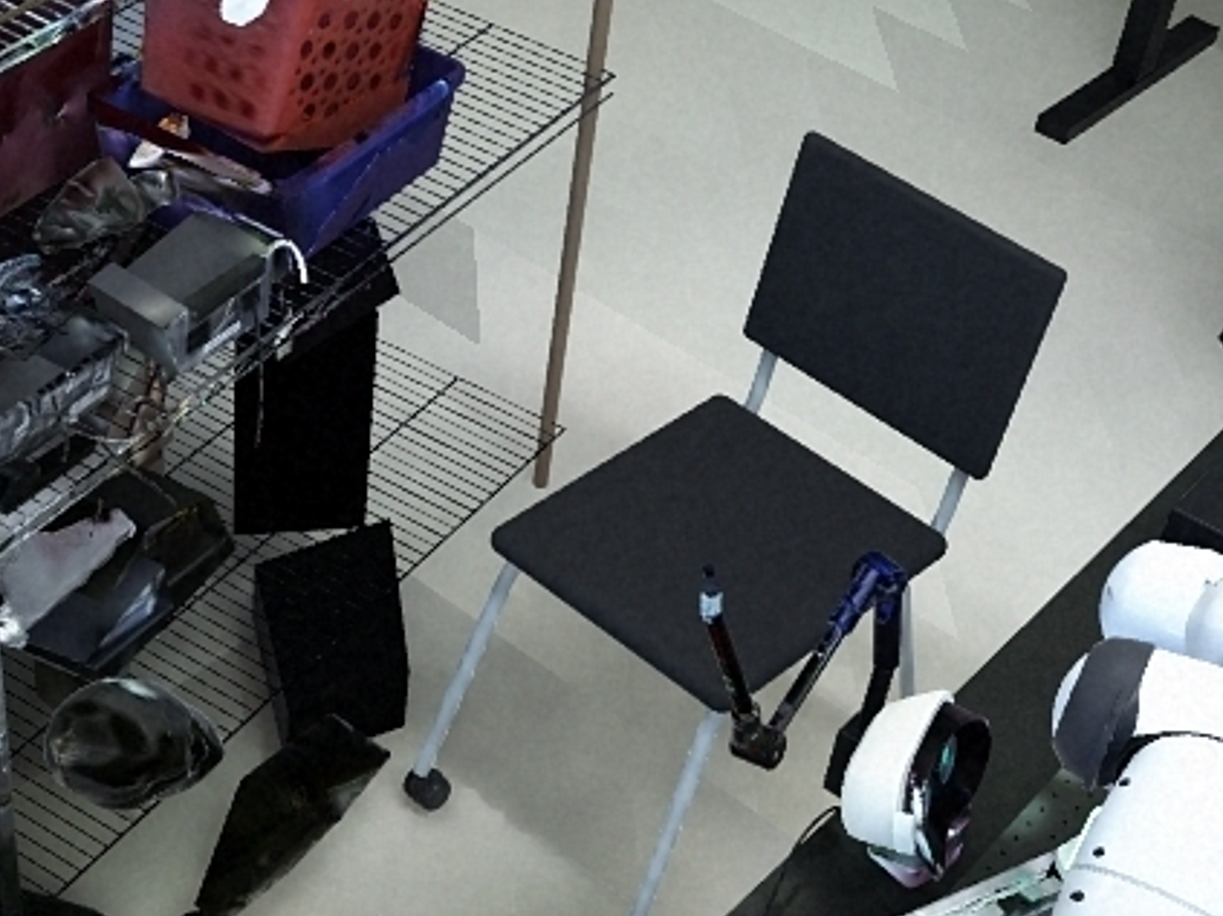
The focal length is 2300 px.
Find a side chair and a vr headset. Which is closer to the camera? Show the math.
Side chair: at (897, 322), depth ~ 286.4 cm
Vr headset: at (900, 758), depth ~ 203.9 cm
Compare the depths: 203.9 < 286.4
Answer: vr headset
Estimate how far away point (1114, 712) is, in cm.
149.6
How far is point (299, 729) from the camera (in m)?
3.089
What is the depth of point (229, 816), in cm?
292.6
